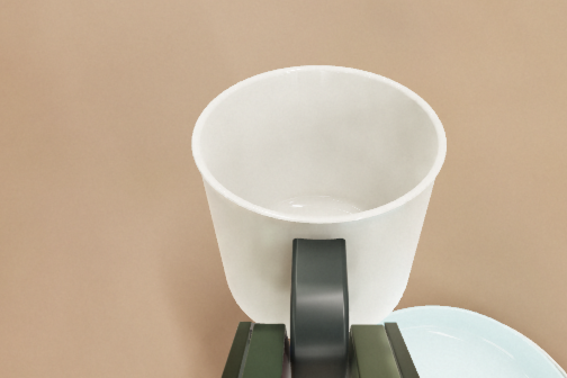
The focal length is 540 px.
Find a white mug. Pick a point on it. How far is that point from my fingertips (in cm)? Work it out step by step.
Where the fingertips would meet: at (317, 350), depth ≈ 18.1 cm
White mug: at (324, 204), depth ≈ 27.4 cm
Ahead = object depth - fingertip depth = 27.4 - 18.1 = 9.3 cm
Right of the fingertips ≈ 0.5 cm
Down from the fingertips ≈ -5.0 cm
Straight-line distance = sqrt(ahead^2 + right^2 + down^2) = sqrt(9.3^2 + 0.5^2 + (-5.0)^2) = 10.6 cm
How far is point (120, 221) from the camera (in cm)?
34.9
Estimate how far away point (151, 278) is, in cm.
33.8
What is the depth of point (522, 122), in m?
0.405
